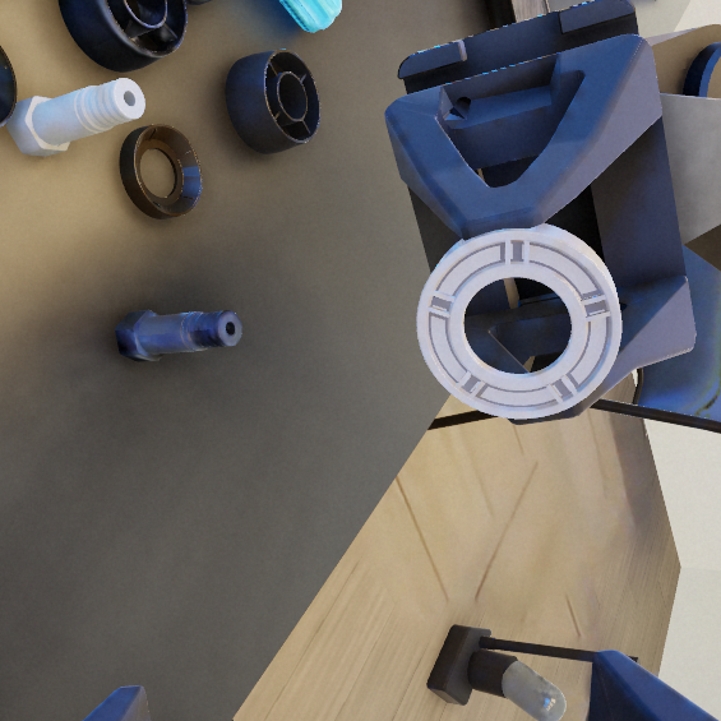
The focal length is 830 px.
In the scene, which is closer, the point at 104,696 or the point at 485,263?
the point at 485,263

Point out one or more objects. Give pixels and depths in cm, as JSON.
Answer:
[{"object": "black wheel", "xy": [280, 81], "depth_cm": 39.0}, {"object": "white bolt", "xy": [87, 114], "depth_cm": 27.9}, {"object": "grey hubcap", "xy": [475, 262], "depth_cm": 15.6}, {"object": "dark bolt", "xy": [139, 346], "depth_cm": 32.8}]

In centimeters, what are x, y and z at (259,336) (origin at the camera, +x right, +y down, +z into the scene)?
(-4.9, -1.2, 40.5)

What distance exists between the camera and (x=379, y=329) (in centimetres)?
49.6

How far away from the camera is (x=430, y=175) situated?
0.182 m

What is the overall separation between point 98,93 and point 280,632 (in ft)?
0.860

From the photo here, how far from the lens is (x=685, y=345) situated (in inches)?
8.45

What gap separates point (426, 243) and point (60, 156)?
0.526ft

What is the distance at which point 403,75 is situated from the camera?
231mm

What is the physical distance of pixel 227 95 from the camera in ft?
1.279

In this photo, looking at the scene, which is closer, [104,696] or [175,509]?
[104,696]

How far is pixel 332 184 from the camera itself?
1.517ft

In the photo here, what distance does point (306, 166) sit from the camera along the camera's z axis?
0.443 metres

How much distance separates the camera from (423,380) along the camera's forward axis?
53.7 cm

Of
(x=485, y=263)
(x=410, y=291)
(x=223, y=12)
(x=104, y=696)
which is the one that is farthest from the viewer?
(x=410, y=291)

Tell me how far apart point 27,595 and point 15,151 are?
158mm

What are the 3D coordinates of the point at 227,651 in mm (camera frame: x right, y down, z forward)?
(-60, 132, 376)

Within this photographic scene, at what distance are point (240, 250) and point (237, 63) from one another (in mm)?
88
